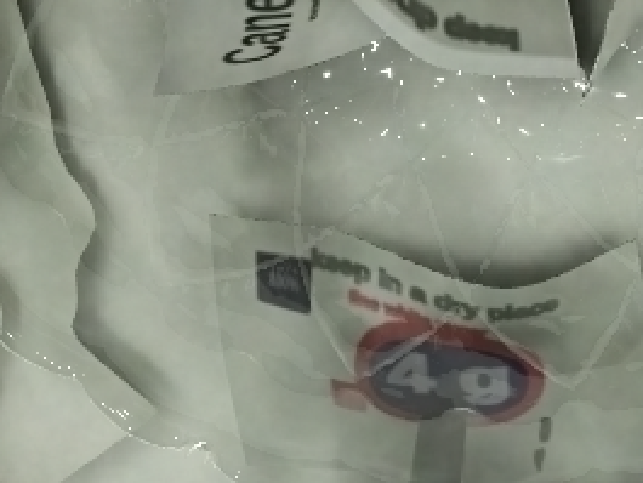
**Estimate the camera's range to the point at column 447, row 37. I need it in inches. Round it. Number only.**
5

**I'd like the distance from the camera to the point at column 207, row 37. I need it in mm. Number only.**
139

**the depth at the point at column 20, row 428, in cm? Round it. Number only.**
17

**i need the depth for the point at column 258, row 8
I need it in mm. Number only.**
138

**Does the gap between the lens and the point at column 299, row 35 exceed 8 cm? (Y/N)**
Y

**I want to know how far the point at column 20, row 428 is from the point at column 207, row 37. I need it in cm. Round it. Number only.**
6

